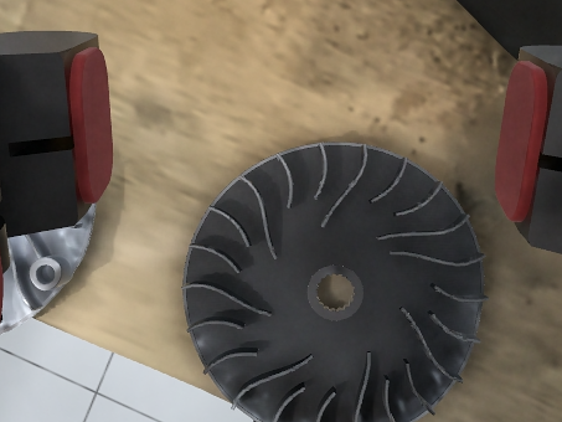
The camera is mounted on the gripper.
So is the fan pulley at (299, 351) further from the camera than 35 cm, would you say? No
